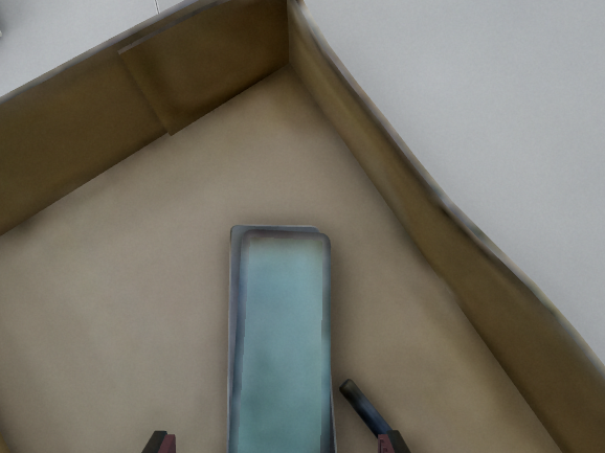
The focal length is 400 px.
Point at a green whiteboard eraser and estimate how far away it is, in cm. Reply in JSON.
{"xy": [267, 335], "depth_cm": 17.1}
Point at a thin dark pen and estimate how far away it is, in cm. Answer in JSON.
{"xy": [367, 417], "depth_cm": 18.7}
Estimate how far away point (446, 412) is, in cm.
19.6
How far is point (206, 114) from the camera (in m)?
0.224
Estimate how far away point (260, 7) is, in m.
0.179
